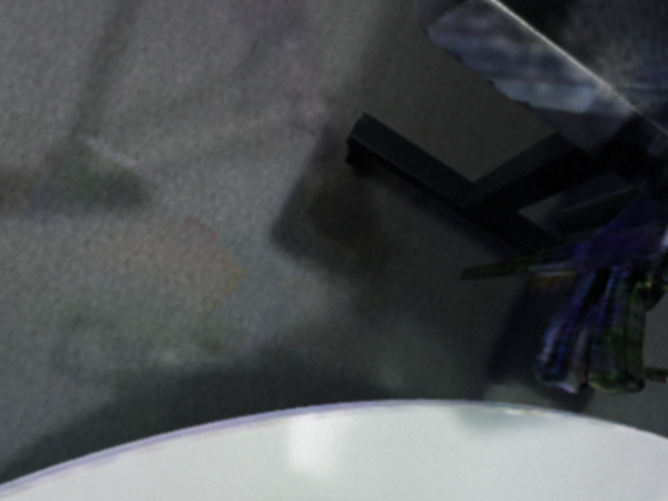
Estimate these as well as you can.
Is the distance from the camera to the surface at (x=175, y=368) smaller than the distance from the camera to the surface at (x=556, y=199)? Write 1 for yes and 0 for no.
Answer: 1
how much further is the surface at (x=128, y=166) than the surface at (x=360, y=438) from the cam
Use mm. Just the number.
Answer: 736
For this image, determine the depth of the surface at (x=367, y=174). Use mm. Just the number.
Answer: 1022
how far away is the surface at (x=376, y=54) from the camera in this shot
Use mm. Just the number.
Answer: 1076
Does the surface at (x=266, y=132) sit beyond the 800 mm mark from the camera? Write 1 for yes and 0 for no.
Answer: 1
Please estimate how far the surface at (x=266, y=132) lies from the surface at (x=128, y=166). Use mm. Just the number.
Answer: 280
